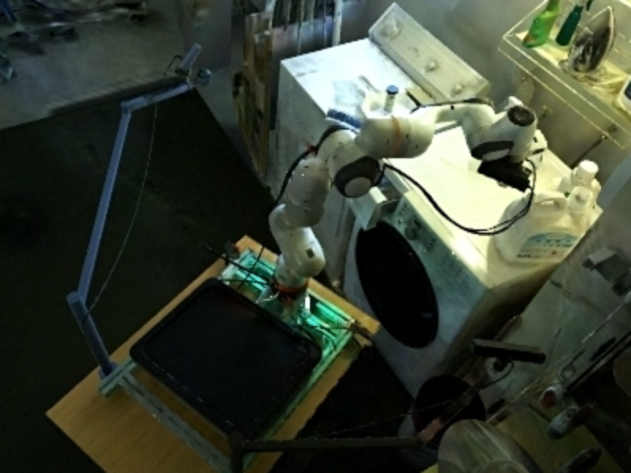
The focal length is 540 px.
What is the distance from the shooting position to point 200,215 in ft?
10.390

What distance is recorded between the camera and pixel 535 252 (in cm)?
179.7

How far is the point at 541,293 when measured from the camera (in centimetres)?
163.6

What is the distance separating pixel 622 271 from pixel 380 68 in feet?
5.399

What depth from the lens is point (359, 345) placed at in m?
1.827

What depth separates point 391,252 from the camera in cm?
211.6

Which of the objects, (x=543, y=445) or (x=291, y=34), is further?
(x=291, y=34)

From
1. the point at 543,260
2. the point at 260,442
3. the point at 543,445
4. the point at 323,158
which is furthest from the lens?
the point at 543,260

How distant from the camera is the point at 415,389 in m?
2.475

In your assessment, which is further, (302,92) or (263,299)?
(302,92)

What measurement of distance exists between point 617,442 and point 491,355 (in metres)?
0.547

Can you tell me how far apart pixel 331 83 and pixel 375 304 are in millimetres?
1035

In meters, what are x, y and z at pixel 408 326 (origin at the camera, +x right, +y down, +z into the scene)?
(0.373, 0.361, 2.193)

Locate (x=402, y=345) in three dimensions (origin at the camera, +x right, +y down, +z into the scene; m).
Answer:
(0.375, 0.472, 2.369)

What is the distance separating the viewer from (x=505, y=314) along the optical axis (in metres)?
2.092

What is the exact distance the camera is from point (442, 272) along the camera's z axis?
1.919m

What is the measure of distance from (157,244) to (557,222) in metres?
2.090

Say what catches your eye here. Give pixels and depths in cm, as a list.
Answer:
- tote (190, 347): 161.5 cm
- iron (600, 45): 197.2 cm
- washer door (392, 302): 223.6 cm
- green spray bottle (540, 24): 207.8 cm
